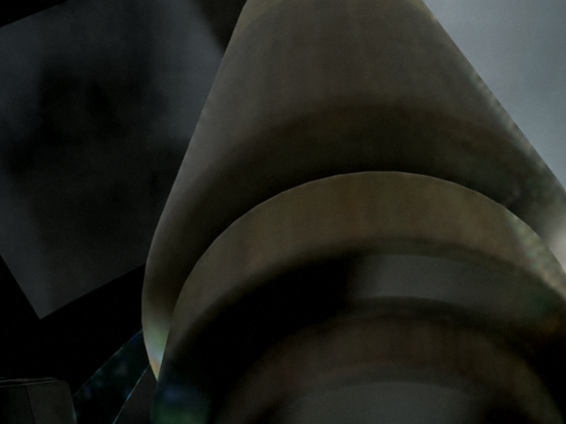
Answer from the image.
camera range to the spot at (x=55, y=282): 34.4 centimeters
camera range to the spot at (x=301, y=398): 8.4 centimeters
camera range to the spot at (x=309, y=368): 8.5 centimeters
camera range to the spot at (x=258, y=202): 11.1 centimeters
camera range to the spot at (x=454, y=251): 8.8 centimeters
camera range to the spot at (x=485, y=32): 29.7 centimeters
